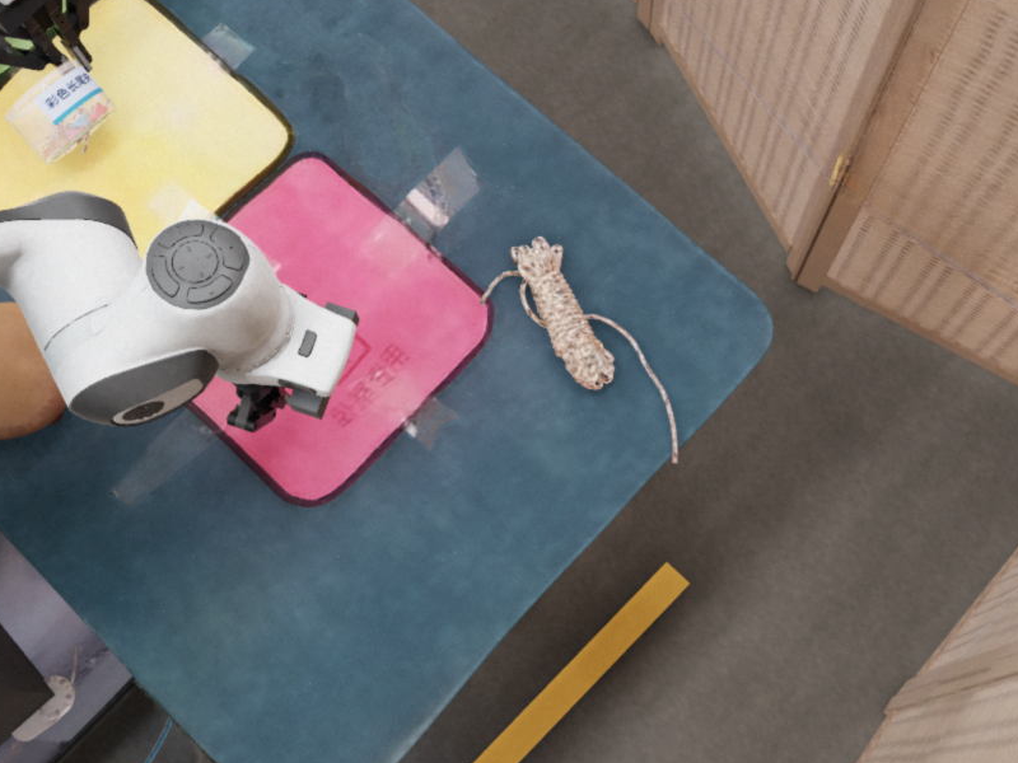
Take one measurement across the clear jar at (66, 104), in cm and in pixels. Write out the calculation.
Real span: about 9.3 cm
Endpoints: (25, 141), (95, 80)
Span in pixels = sqrt((95 - 25)^2 + (141 - 80)^2) = 93 px
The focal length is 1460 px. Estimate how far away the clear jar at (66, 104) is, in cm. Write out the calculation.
Depth = focal length * real span / span in pixels = 1460 * 9.3 / 93 = 146.0 cm
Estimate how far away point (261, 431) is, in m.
1.472
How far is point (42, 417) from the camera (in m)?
1.413
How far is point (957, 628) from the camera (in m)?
2.071
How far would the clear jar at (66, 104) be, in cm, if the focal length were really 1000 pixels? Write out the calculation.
Depth = focal length * real span / span in pixels = 1000 * 9.3 / 93 = 100.0 cm
